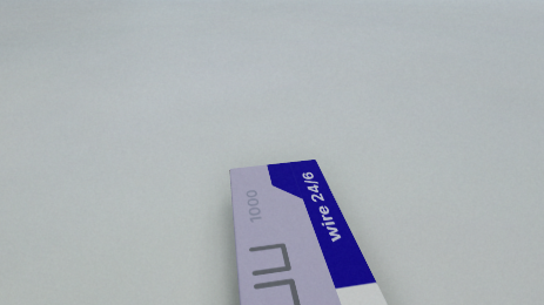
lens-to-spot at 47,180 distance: 11 cm
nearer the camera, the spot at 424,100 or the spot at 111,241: the spot at 111,241
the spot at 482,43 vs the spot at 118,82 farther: the spot at 482,43
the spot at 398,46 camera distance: 25 cm
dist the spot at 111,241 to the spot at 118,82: 14 cm
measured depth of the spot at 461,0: 43 cm
